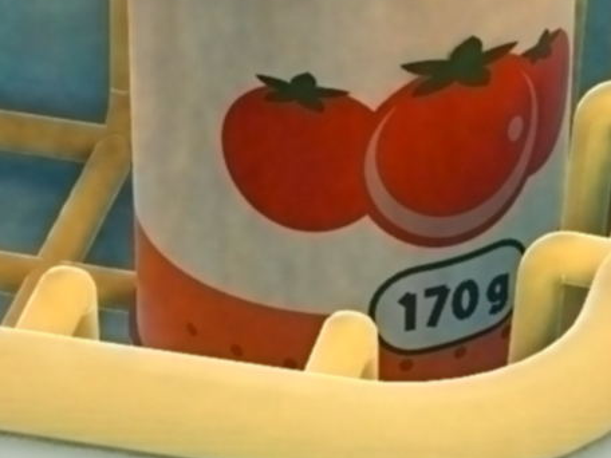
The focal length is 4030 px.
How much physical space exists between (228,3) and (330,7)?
0.033ft

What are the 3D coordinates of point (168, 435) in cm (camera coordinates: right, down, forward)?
(-1.1, 1.7, 32.9)

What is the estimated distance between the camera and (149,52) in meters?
0.391

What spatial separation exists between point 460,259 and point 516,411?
6.7cm

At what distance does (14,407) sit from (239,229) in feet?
0.213

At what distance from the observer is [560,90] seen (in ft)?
1.297

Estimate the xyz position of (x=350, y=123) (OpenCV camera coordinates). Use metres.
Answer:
(0.004, -0.010, 0.381)

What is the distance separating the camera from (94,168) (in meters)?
0.448

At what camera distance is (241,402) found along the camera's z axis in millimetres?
327

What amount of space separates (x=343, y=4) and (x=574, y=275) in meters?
0.042

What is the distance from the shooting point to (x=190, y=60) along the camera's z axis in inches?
15.16

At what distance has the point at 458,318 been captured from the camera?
39.7 centimetres

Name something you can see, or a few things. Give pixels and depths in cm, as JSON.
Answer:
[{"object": "yellow dish rack", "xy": [579, 339], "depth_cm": 33.4}]

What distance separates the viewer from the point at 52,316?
33.7 cm

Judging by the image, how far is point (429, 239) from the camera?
39.0 centimetres
